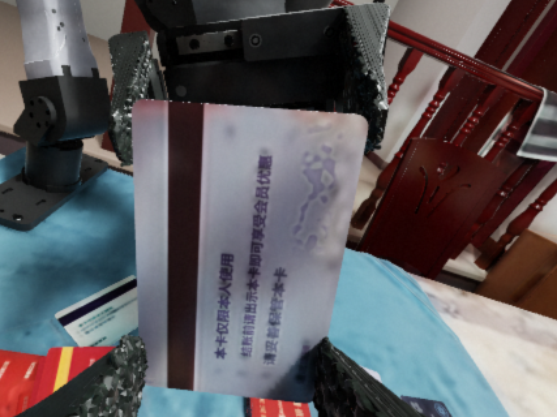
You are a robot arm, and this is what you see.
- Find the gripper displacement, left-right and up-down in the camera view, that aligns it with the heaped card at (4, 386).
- Left 15.6 cm, down 11.3 cm
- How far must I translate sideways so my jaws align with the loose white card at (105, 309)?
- Left 12.0 cm
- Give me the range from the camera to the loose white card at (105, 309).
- 29.1 cm
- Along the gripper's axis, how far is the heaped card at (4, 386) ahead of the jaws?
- 9.0 cm
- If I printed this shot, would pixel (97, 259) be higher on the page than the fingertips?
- Yes
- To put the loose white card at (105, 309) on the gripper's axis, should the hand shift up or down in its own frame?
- Down
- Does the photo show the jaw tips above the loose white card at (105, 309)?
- No
